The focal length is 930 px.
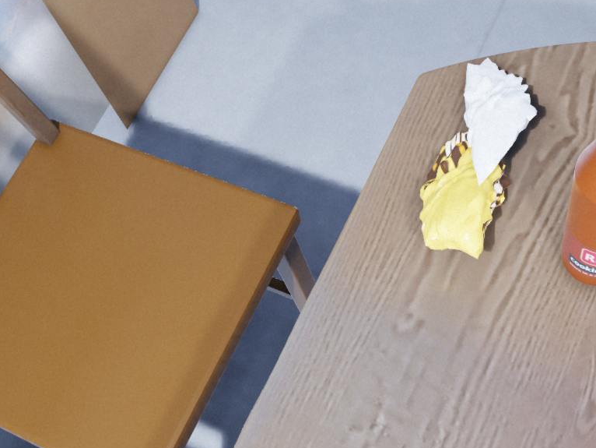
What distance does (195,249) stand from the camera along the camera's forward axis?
1.27 metres

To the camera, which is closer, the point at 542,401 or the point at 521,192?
the point at 542,401

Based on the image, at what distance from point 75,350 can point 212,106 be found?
821 mm

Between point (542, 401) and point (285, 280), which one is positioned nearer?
point (542, 401)

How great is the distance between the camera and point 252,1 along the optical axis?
204.4 centimetres

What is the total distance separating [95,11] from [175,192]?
0.57 metres

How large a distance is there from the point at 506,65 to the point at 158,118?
109.2 centimetres

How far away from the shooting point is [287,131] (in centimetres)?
188.1

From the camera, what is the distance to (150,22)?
1901 mm

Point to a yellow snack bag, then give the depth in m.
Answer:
[457,207], 0.846 m

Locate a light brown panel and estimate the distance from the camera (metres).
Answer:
(110, 10), 1.769 metres

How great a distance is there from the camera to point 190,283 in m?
1.25

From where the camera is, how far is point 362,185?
179.5cm

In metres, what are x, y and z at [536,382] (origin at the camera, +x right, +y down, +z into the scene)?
(0.219, 0.145, 0.839)

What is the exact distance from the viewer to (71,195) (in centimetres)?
134.9

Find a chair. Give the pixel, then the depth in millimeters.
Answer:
(65, 339), 1251 millimeters

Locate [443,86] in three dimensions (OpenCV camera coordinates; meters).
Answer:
(0.157, -0.148, 0.997)

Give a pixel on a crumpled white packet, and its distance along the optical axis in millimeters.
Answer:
(491, 134), 888 millimeters

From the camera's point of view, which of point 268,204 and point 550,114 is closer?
point 550,114

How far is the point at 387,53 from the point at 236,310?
2.884 ft

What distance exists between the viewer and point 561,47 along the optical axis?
0.99 metres
